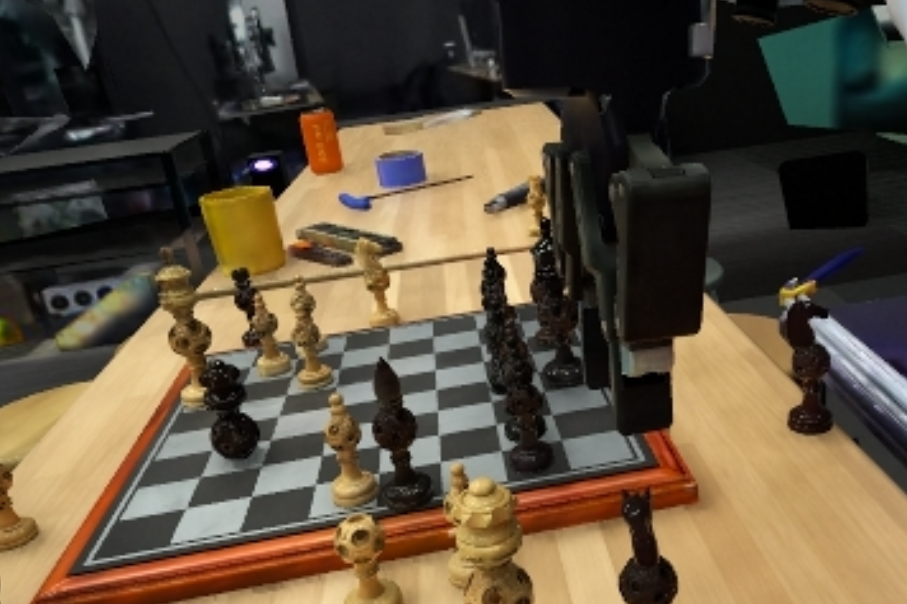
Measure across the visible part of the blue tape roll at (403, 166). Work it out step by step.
True size ≈ 8.6 cm
Edge pixels: (377, 172), (424, 163)
Apparent size = √((424 - 377)² + (172 - 163)²) = 48 px
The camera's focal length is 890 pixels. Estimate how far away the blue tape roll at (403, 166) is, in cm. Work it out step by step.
Depth = focal length · true size / apparent size = 890 · 8.6 / 48 = 159.5 cm
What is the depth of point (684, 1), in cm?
28.8
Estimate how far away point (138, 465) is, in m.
0.61
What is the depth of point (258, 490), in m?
0.56
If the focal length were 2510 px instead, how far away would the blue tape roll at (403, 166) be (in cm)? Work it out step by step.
Depth = focal length · true size / apparent size = 2510 · 8.6 / 48 = 449.7 cm
